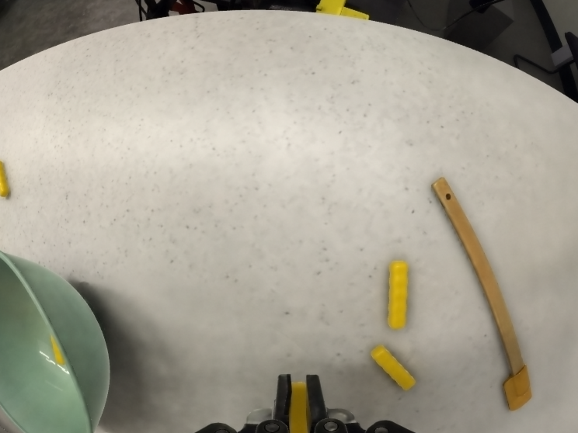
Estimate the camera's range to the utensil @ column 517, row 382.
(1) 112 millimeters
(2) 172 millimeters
(2) 172 millimeters
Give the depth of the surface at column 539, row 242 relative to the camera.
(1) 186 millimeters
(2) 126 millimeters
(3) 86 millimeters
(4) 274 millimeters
(1) 186 millimeters
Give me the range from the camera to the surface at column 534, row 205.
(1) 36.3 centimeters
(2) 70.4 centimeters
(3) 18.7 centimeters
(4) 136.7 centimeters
(3) 18.7 centimeters
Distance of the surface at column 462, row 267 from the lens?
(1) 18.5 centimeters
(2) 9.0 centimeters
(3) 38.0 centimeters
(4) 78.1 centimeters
(1) 18.5 centimeters
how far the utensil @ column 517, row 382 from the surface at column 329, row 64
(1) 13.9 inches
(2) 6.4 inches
(1) 13.9 inches
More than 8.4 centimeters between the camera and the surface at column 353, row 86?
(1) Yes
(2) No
(1) Yes
